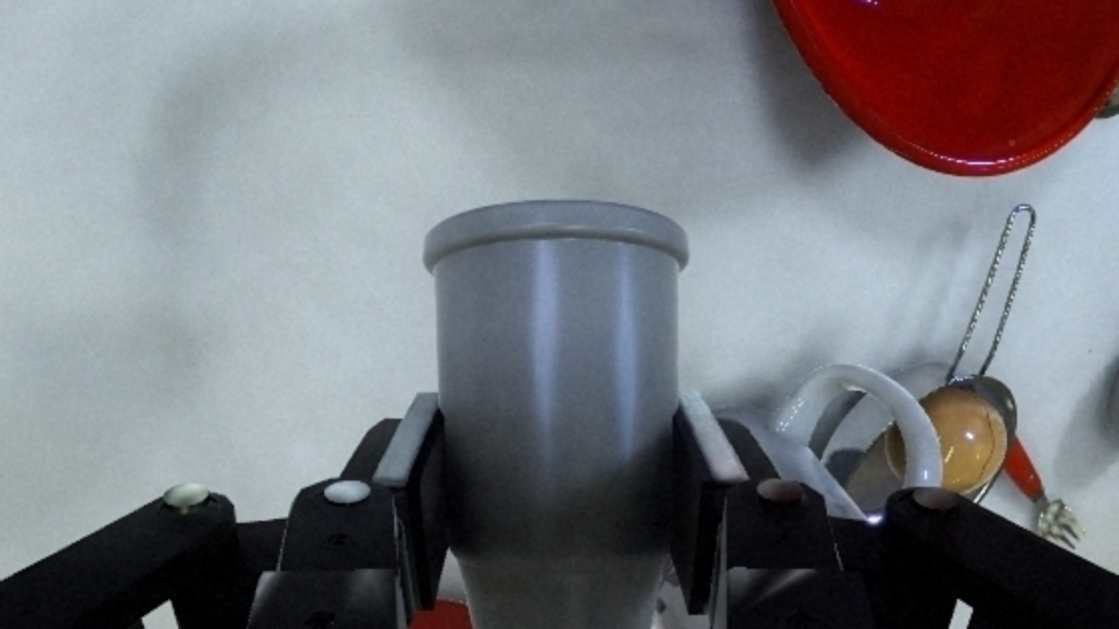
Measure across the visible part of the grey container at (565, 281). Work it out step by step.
Actual size ~ 3.4 cm
Opposite edges: (444, 437), (672, 437)
Apparent size = 672 - 444 = 228 px
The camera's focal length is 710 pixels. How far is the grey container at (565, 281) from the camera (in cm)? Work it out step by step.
Distance from the camera = focal length * actual size / apparent size = 710 * 3.4 / 228 = 10.6 cm
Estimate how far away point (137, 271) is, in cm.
18.8
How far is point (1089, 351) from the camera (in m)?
0.300
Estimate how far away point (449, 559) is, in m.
0.252
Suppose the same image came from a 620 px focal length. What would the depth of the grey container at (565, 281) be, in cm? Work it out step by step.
Distance from the camera = focal length * actual size / apparent size = 620 * 3.4 / 228 = 9.2 cm
